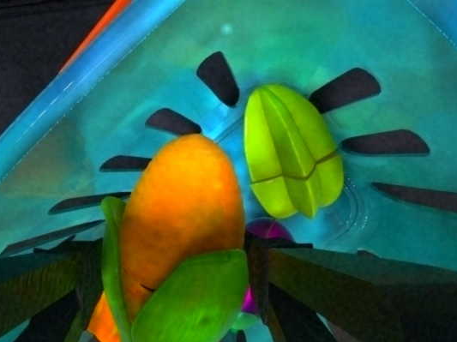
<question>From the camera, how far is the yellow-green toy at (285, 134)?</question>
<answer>Along the camera's viewing axis, the yellow-green toy at (285, 134) is 168mm out.</answer>
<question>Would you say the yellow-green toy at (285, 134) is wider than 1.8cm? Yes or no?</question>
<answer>Yes</answer>
